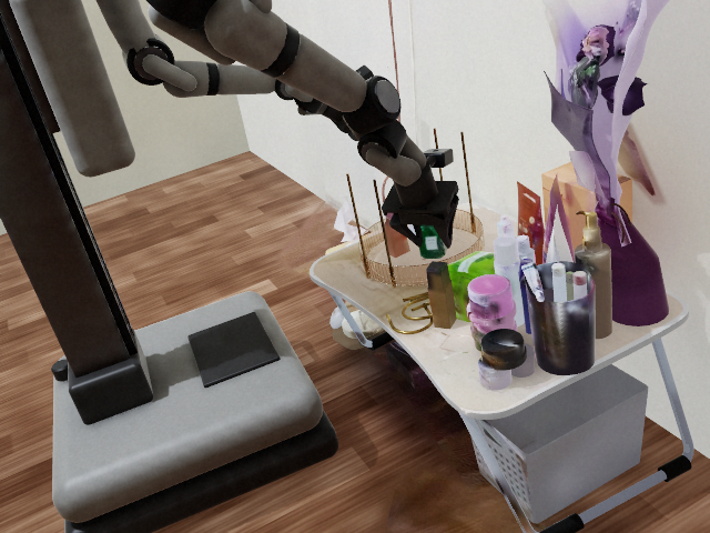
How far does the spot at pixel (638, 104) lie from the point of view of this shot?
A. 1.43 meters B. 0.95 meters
B
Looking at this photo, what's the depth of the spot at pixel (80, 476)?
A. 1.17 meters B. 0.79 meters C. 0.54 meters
A
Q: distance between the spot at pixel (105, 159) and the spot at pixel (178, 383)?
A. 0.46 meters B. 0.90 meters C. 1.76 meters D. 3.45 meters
A
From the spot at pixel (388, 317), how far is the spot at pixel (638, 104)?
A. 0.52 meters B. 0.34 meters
A
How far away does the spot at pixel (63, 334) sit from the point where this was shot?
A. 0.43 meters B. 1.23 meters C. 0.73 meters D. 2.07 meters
B
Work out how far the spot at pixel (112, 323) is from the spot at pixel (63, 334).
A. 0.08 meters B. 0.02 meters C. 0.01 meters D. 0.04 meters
A
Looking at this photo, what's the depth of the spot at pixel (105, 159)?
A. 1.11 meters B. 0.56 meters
A
